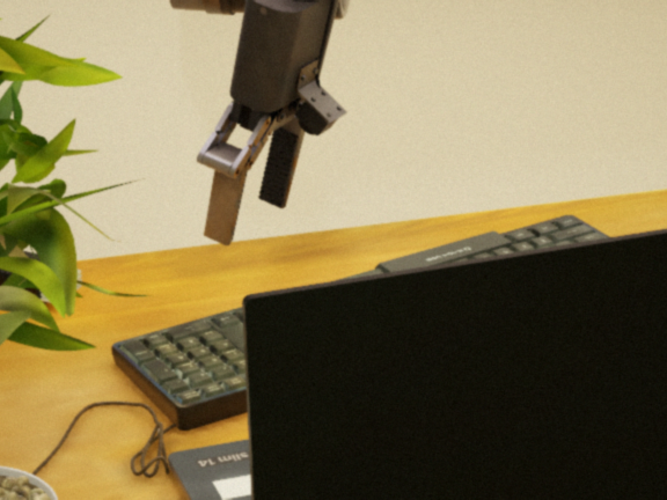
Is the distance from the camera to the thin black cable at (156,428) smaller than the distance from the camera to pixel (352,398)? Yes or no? no
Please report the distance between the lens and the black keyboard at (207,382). 1.74 m
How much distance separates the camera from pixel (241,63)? 1.68 m
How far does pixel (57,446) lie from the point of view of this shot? 1.69 m
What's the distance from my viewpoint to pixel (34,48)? 1.22 m
